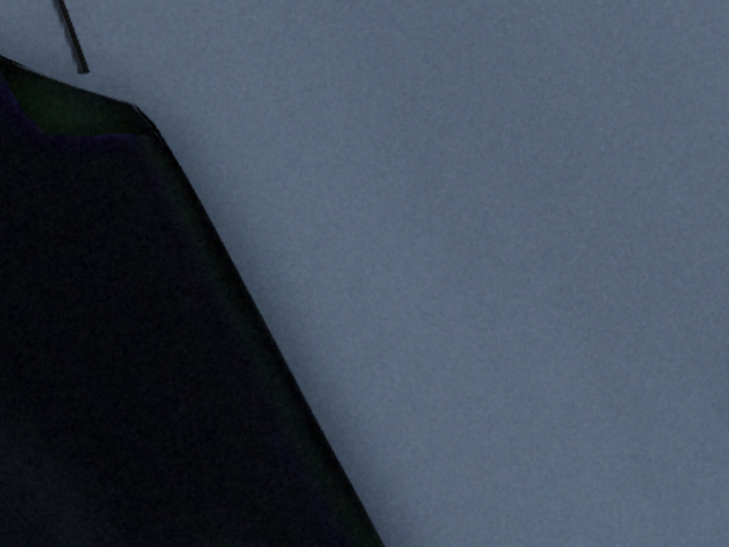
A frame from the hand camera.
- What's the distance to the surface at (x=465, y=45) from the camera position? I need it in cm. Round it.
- Looks like 15 centimetres.
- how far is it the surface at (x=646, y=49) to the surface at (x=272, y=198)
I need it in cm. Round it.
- About 5 centimetres apart.
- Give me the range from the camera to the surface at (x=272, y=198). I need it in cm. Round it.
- It's about 15 centimetres away.
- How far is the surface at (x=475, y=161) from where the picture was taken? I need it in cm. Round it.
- The camera is 15 centimetres from the surface at (x=475, y=161).
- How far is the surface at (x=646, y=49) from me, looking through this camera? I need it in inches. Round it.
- 6 inches from the camera.
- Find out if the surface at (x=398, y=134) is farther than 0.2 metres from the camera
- no
